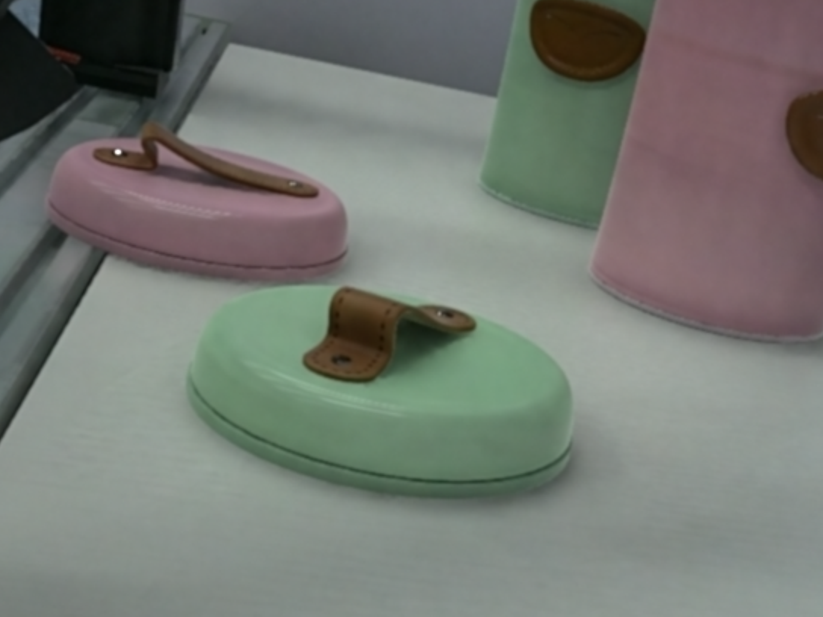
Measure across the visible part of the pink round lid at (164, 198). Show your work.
Physical size ≈ 10.8 cm
Edge pixels: (57, 162), (346, 260)
Size in the image = sqrt((346 - 57)^2 + (260 - 162)^2) = 305 px
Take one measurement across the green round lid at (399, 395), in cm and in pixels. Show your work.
Physical size ≈ 10.5 cm
Edge pixels: (193, 354), (571, 430)
Size in the image = sqrt((571 - 193)^2 + (430 - 354)^2) = 386 px
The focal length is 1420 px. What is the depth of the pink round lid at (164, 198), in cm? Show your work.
Depth = focal length * physical size / size in the image = 1420 * 10.8 / 305 = 50.3 cm
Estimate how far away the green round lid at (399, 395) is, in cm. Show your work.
Depth = focal length * physical size / size in the image = 1420 * 10.5 / 386 = 38.6 cm
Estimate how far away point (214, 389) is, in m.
0.376
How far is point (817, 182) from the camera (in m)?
0.553
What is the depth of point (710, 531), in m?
0.388
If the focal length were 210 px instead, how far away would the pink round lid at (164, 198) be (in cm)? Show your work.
Depth = focal length * physical size / size in the image = 210 * 10.8 / 305 = 7.4 cm
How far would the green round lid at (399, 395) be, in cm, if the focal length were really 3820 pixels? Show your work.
Depth = focal length * physical size / size in the image = 3820 * 10.5 / 386 = 103.9 cm
